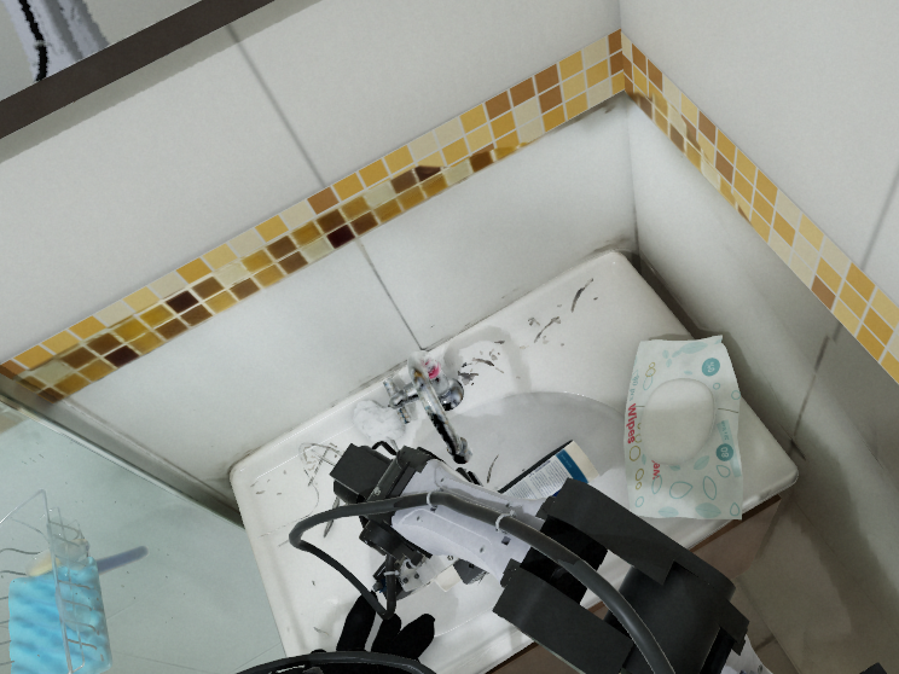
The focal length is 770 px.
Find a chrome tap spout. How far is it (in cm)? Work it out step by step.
Pixel: (421, 367)
Edge pixels: (415, 351), (461, 463)
Size in pixels = sqrt((461 - 415)**2 + (463 - 351)**2) = 121 px
True size ~ 11.6 cm
Depth = focal length * true size / size in pixels = 770 * 11.6 / 121 = 73.8 cm
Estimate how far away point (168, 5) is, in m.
0.473
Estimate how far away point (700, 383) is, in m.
0.819
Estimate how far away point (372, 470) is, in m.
0.711
